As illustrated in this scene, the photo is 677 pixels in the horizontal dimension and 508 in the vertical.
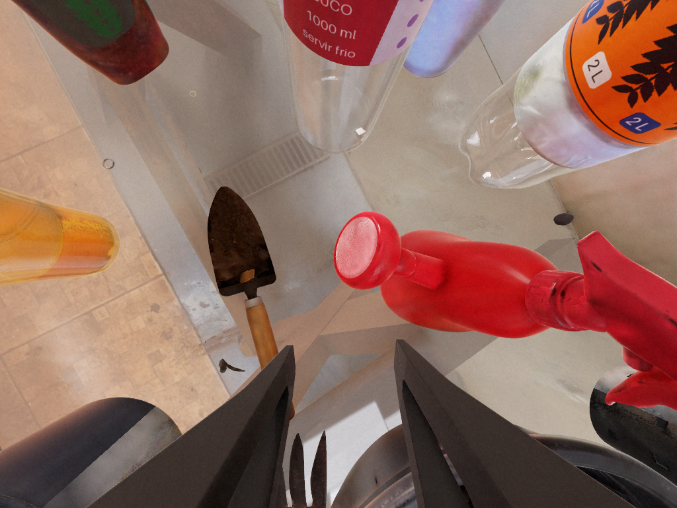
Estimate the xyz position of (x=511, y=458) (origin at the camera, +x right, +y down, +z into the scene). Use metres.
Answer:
(0.030, 0.035, 0.047)

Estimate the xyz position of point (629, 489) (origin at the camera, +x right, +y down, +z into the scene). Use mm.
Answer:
(211, 171, 196)

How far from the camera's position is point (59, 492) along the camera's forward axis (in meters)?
0.17

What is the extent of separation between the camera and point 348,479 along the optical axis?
0.23 meters

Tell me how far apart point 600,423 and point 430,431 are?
1.266 ft

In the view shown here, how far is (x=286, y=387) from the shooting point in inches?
3.82

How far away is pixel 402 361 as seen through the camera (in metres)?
0.09

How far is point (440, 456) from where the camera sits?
8.2 centimetres

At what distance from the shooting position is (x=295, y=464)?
0.29 m

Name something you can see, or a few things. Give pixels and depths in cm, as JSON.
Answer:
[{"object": "red spray bottle", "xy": [484, 294], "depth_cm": 17.0}, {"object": "flat tined fork", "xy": [320, 465], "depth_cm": 29.1}, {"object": "wooden handled trowel", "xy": [237, 256], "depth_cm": 28.5}]

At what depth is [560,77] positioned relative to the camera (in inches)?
6.81

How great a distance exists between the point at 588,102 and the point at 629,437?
1.144 ft

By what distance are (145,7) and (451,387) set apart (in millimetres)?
367

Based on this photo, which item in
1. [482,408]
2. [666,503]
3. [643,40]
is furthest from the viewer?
[666,503]

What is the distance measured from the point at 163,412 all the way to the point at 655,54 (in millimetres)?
446

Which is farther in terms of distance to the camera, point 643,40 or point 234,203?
point 234,203

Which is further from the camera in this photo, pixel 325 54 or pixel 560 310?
pixel 325 54

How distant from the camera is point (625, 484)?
0.20 metres
